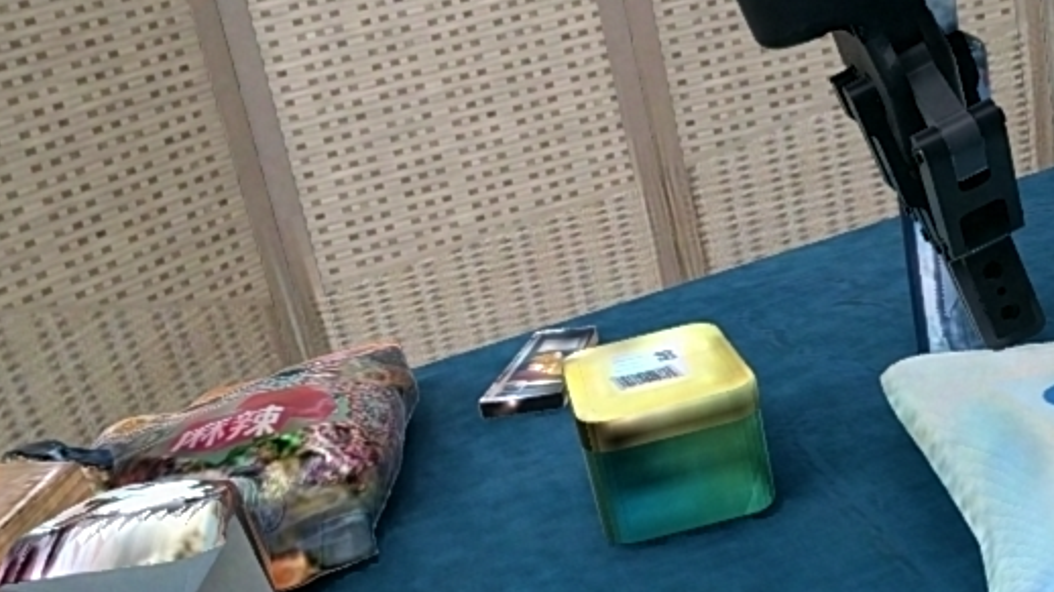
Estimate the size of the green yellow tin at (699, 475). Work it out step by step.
Actual span ≈ 7.1 cm
Edge pixels: (594, 499), (768, 461)
Apparent span = √((768 − 594)² + (499 − 461)²) = 178 px
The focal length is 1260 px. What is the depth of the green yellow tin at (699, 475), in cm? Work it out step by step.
Depth = focal length × actual span ÷ apparent span = 1260 × 7.1 ÷ 178 = 50.3 cm
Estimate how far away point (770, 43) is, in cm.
39.1
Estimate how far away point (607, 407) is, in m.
0.489
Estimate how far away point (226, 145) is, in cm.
142.2
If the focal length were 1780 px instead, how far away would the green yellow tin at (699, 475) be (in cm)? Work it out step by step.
Depth = focal length × actual span ÷ apparent span = 1780 × 7.1 ÷ 178 = 71.0 cm
